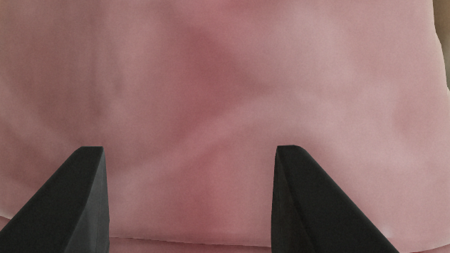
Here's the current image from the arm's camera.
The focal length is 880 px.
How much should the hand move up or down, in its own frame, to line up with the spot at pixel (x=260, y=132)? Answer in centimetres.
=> down by 1.4 cm
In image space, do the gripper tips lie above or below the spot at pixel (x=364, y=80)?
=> below
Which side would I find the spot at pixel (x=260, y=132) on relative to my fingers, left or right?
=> right
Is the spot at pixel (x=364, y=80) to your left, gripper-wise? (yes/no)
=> no
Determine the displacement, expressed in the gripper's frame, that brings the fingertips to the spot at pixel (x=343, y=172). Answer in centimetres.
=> right by 2.4 cm, then down by 1.9 cm, then forward by 2.4 cm
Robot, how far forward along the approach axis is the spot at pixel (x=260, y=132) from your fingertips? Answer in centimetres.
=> 2.7 cm
